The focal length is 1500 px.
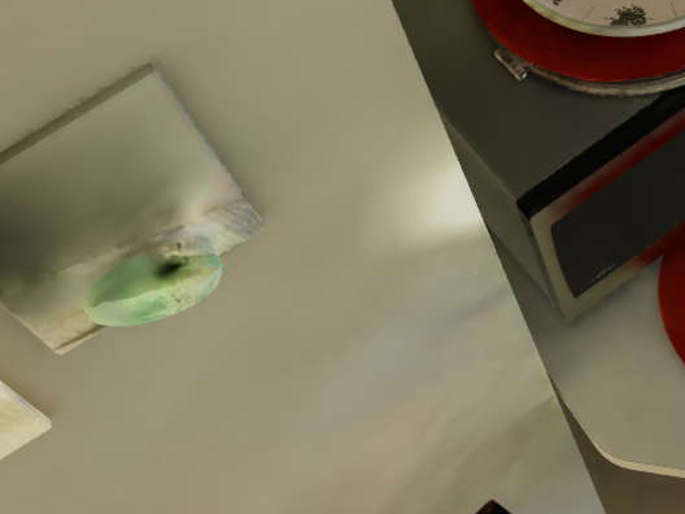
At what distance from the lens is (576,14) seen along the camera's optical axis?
1.631m

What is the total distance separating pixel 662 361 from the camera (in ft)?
5.864

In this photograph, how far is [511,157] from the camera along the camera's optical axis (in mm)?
1617

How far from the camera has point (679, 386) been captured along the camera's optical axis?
176.8 centimetres

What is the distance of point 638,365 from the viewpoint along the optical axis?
1794 millimetres

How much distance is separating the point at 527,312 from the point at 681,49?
41.8 centimetres

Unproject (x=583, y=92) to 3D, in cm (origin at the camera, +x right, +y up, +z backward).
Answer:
(26.4, 18.0, -162.8)

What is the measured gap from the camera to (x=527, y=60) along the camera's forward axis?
5.405ft

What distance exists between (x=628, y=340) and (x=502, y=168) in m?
0.331

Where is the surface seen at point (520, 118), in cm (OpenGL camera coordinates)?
(19.6, 15.2, -163.6)

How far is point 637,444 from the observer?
175.0 centimetres

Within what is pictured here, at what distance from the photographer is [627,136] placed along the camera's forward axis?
1592 mm

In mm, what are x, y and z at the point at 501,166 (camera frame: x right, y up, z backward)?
(172, 98, -1615)

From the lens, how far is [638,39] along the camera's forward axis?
162.6cm

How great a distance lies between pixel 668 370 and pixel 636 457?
0.380ft
